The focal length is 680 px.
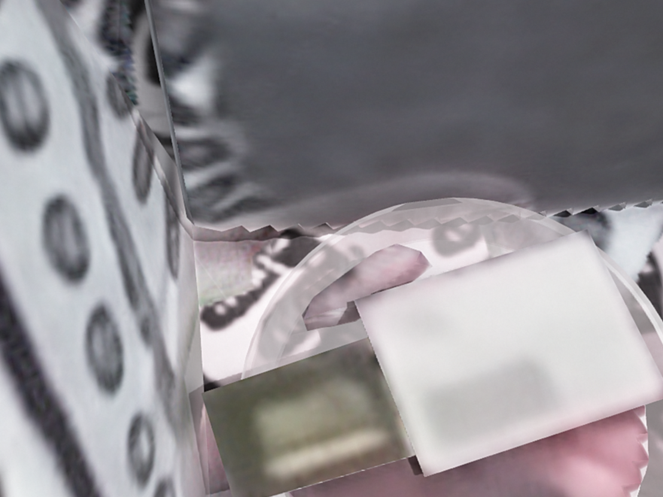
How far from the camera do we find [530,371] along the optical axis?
131 mm

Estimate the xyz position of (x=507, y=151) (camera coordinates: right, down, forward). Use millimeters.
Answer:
(35, -19, 136)

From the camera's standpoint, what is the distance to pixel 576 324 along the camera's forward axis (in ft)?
0.438

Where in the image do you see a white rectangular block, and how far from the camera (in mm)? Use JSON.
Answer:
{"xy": [451, 399], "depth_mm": 129}

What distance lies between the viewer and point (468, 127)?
12.9cm

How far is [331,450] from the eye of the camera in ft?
0.418

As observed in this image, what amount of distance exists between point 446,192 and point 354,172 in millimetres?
22

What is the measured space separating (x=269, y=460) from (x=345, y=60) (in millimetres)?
74

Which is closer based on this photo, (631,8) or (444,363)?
(631,8)

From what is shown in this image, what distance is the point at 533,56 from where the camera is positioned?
0.380 feet

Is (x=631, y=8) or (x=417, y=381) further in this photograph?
(x=417, y=381)

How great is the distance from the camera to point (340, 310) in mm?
142

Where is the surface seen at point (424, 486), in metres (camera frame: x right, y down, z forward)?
(0.018, 0.045, 0.127)

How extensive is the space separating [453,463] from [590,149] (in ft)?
0.225

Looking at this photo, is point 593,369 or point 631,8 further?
point 593,369

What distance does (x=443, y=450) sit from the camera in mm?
126

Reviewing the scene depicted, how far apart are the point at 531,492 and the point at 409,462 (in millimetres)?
23

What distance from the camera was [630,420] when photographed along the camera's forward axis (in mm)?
130
